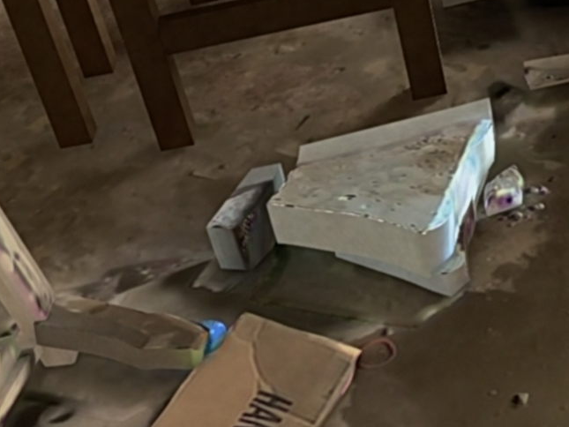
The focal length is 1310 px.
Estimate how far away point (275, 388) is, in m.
1.094
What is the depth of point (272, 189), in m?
1.283
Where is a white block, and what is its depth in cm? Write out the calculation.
Position in the image: (430, 183)
Edges: (297, 162), (477, 198)
Size in the image = √((477 − 297)² + (198 − 162)²) = 184 px
Actual size ≈ 17.6 cm
Distance = focal length × actual size / size in the image = 1310 × 17.6 / 184 = 125.3 cm
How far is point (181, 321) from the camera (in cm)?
115.7
